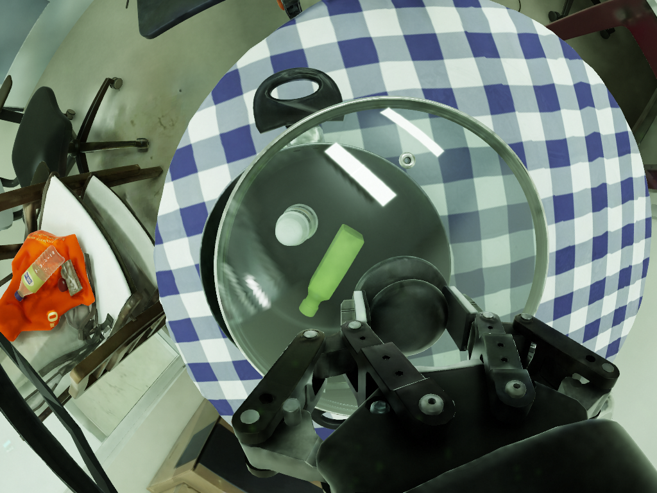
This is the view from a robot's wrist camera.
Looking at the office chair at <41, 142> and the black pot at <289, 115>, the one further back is the office chair.
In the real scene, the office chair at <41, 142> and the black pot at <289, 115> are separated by 118.9 cm, point to point.
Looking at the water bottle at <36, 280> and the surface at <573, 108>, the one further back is the water bottle at <36, 280>.
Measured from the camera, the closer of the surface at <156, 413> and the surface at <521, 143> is the surface at <521, 143>.
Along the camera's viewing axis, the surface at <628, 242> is 32.7 cm out.
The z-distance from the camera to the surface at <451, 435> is 6.1 cm.
